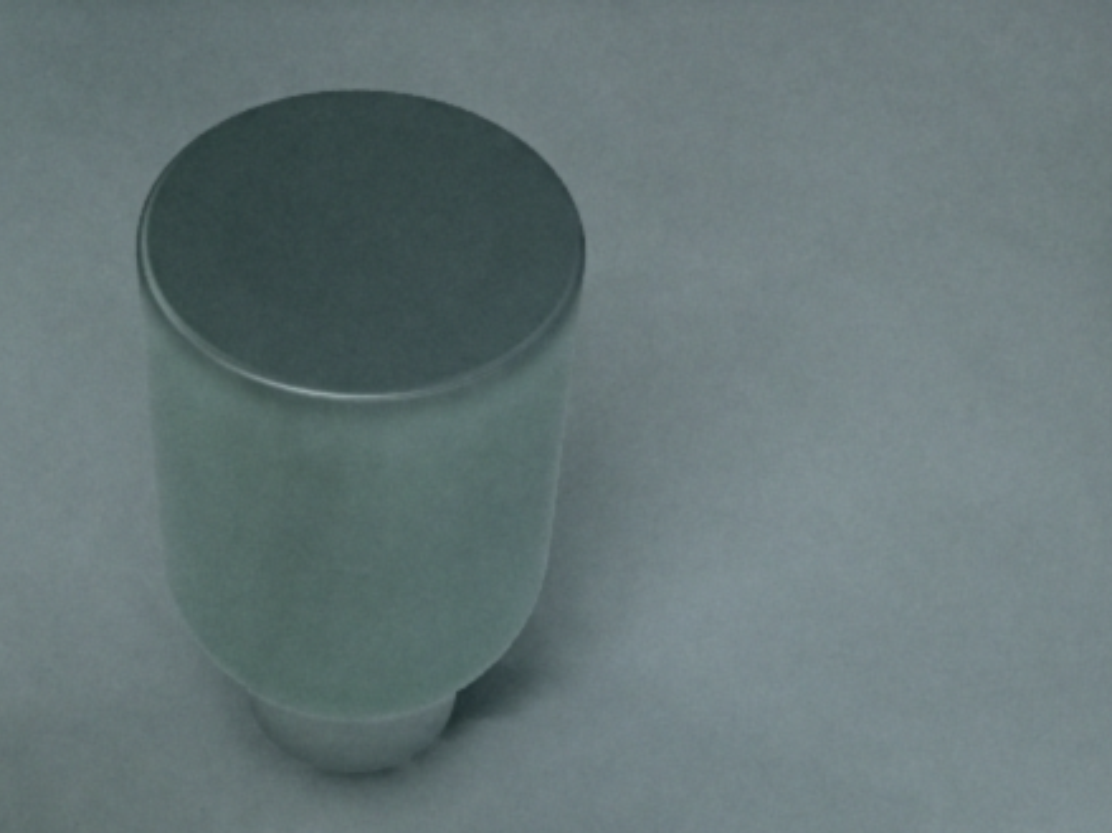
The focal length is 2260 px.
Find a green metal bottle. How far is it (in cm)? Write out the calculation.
Pixel: (335, 292)
Endpoints: (149, 430), (564, 430)
Span in the image = 564 - 149 = 415 px
Real span ≈ 6.8 cm
Distance from the camera = focal length · real span / span in the image = 2260 · 6.8 / 415 = 37.0 cm
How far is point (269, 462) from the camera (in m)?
0.352
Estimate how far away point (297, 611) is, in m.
0.379
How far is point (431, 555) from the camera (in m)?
0.369
